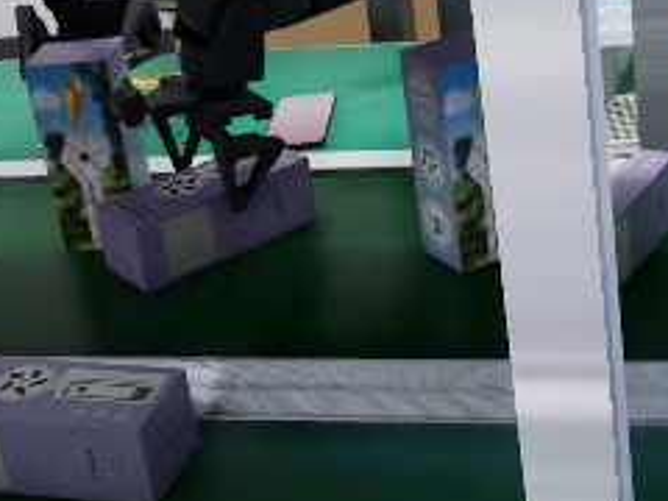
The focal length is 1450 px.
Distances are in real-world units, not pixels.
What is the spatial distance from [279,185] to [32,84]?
247 mm

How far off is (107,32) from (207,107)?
26.6cm

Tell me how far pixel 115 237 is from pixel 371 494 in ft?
1.435

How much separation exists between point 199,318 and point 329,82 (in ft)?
1.792

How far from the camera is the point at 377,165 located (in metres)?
1.492

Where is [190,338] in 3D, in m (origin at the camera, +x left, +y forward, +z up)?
(0.122, 1.243, -0.074)

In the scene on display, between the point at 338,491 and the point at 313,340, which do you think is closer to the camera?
the point at 338,491

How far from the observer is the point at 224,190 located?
1345 mm

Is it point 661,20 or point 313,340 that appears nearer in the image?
point 313,340

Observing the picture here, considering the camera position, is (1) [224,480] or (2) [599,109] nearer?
(2) [599,109]

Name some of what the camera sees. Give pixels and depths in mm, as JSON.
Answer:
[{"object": "lilac box", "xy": [160, 251], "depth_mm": 1319}]

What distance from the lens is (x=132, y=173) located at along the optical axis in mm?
1388

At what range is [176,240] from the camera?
132.6cm

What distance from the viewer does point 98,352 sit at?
1243 millimetres

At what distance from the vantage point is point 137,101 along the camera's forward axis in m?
1.278

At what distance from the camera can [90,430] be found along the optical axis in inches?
40.02

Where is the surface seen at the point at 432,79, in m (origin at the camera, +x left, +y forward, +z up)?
(-0.082, 1.205, 0.143)

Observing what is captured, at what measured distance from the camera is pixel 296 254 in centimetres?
135.7
